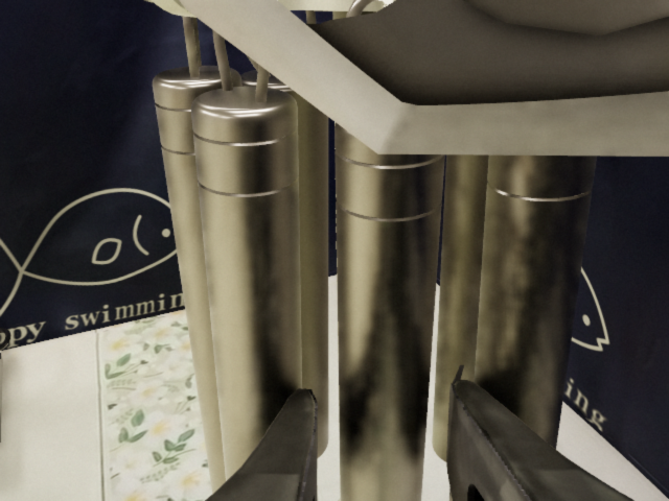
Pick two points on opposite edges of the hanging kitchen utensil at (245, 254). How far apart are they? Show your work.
Real size: about 1.5 cm
Edge pixels: (205, 255), (299, 253)
Apparent size = sqrt((299 - 205)^2 + (255 - 253)^2) = 94 px
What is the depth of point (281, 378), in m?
0.108
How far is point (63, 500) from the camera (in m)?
0.526
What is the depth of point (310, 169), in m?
0.135
